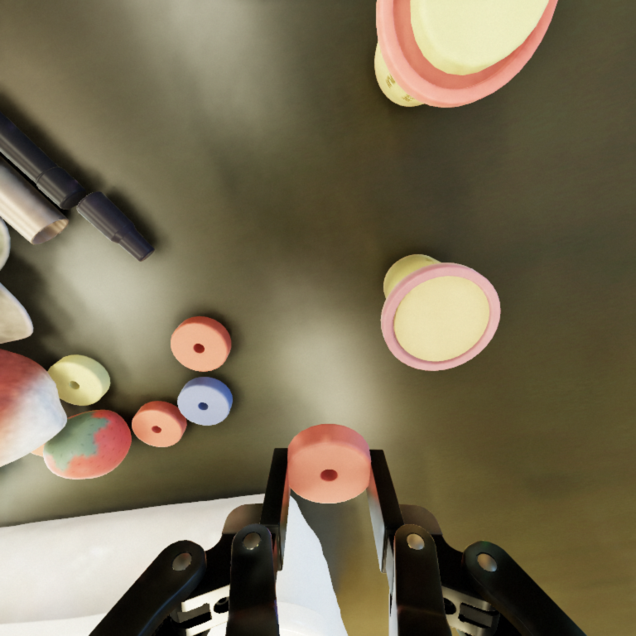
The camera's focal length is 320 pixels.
The segment joining the toy strawberry near (x=83, y=435) and the beige cylinder near (x=36, y=215) has a length of 138 mm.
The distance from the camera to the orange disc near (x=341, y=458) is 127 mm.
The depth of the beige cylinder near (x=36, y=215) is 162 mm.
The orange disc near (x=341, y=458) and the black marker near (x=58, y=180) are 191 mm apart.
The depth at point (x=547, y=21) is 98 mm.
The black marker near (x=58, y=180) sits 159 mm from the camera.
The yellow disc near (x=74, y=378) has a depth from the camera of 215 mm.
As far as I can tell, the toy strawberry near (x=83, y=435) is 209 mm from the camera.
